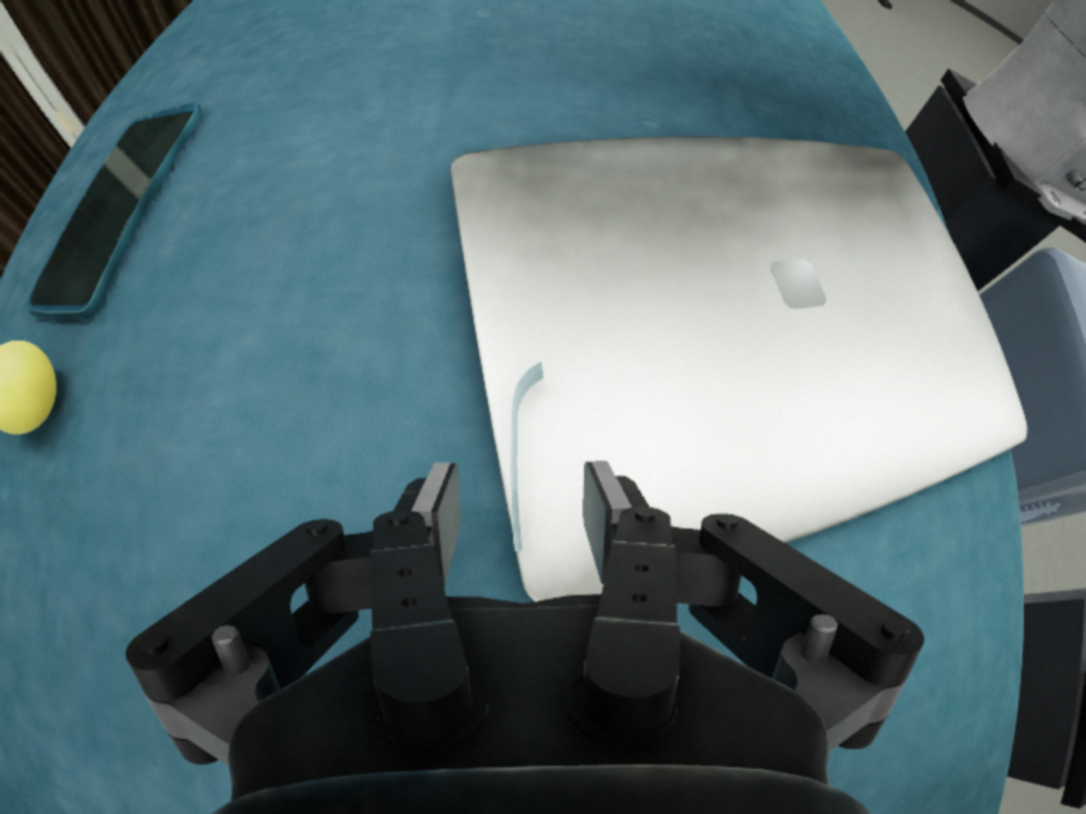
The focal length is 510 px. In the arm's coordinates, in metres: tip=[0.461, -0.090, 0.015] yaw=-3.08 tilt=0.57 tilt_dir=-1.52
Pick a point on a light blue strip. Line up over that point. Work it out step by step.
Light blue strip: pixel (530, 373)
Where the gripper would land: (521, 509)
Gap right in the image ~ 0.005 m
Gap up in the image ~ 0.047 m
Image right, in the arm's axes = (cos(yaw), sin(yaw)) = (cos(-3.08), sin(-3.08)) = (-0.998, -0.062)
Image up, in the arm's axes = (-sin(yaw), cos(yaw)) = (0.062, -0.998)
Move = gap right * image right + gap up * image up = 0.005 * (-0.998, -0.062) + 0.047 * (0.062, -0.998) = (-0.002, -0.047) m
New position = tip + move = (0.461, -0.090) + (-0.002, -0.047) = (0.459, -0.137) m
Distance to move = sqrt((-0.002)**2 + (-0.047)**2) = 0.047 m
Lined up before the move (within 0.02 m)? 0.047 >= 0.02, so no
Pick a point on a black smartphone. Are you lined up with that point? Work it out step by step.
Black smartphone: pixel (88, 272)
Where the gripper would land: (521, 509)
Gap right in the image ~ -0.261 m
Gap up in the image ~ 0.128 m
Image right, in the arm's axes = (cos(yaw), sin(yaw)) = (cos(-3.08), sin(-3.08)) = (-0.998, -0.062)
Image up, in the arm's axes = (-sin(yaw), cos(yaw)) = (0.062, -0.998)
Move = gap right * image right + gap up * image up = -0.261 * (-0.998, -0.062) + 0.128 * (0.062, -0.998) = (0.268, -0.112) m
New position = tip + move = (0.461, -0.090) + (0.268, -0.112) = (0.729, -0.202) m
Distance to move = sqrt(0.268**2 + (-0.112)**2) = 0.290 m
Lined up (within 0.02 m)? 0.290 >= 0.02, so no
